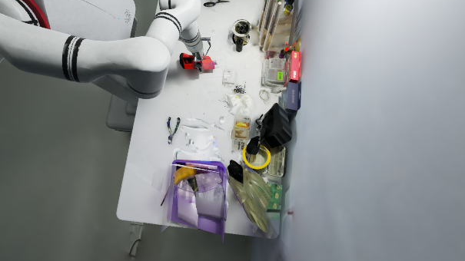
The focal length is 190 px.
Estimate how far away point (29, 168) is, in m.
1.532
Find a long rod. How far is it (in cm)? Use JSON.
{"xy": [275, 21], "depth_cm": 61.6}
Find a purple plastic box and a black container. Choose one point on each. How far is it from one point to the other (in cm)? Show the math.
Purple plastic box: pixel (172, 214), depth ≈ 69.7 cm
Black container: pixel (272, 130), depth ≈ 63.5 cm
Gap across the image ≈ 46.2 cm
Depth gap = 69.7 - 63.5 = 6.2 cm
Distance = √(gap across the image² + depth gap²) = √(46.2² + 6.2²) = 46.6 cm
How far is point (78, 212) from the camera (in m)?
1.452
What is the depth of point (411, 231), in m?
0.212
